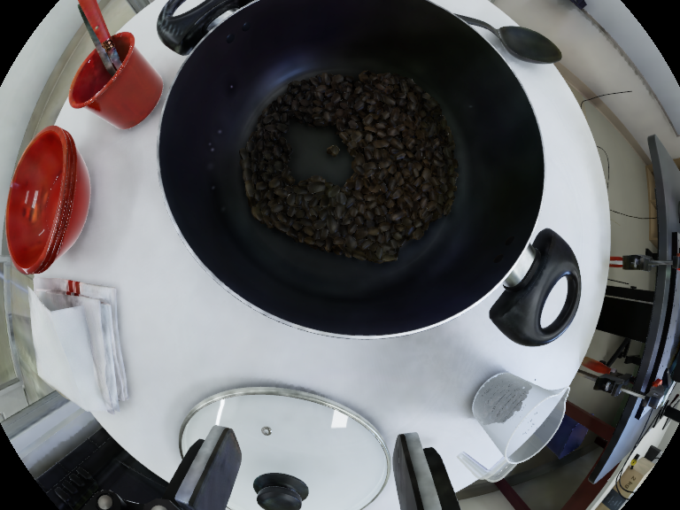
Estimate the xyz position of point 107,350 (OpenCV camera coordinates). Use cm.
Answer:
(-25.6, 10.5, 19.3)

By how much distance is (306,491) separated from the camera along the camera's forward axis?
19.2 centimetres

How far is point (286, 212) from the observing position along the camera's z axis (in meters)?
0.214

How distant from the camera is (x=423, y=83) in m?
0.212

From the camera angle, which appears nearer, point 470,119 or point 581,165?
point 470,119

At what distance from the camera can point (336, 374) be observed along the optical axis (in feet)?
0.747

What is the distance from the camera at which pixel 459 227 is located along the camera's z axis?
0.710 ft

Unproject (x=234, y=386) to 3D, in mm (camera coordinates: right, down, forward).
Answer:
(-104, 129, 220)

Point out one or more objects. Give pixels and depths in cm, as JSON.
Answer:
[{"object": "folded white cloth", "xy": [66, 354], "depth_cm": 15.7}, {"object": "measuring jug", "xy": [523, 424], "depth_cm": 20.4}, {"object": "black pot", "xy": [226, 42], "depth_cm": 12.9}, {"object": "red mug", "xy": [119, 101], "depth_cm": 15.5}, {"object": "beans", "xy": [334, 195], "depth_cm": 21.4}, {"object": "red bowl", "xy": [50, 204], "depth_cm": 17.5}]

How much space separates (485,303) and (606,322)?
38.7 cm

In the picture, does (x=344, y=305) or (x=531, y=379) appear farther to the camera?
(x=531, y=379)

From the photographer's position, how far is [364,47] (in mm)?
195

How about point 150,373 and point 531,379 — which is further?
point 531,379

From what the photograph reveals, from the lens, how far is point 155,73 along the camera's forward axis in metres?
0.183

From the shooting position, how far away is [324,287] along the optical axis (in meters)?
0.211

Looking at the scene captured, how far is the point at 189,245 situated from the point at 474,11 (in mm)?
480

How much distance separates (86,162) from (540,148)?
458mm

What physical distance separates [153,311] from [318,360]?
173 mm
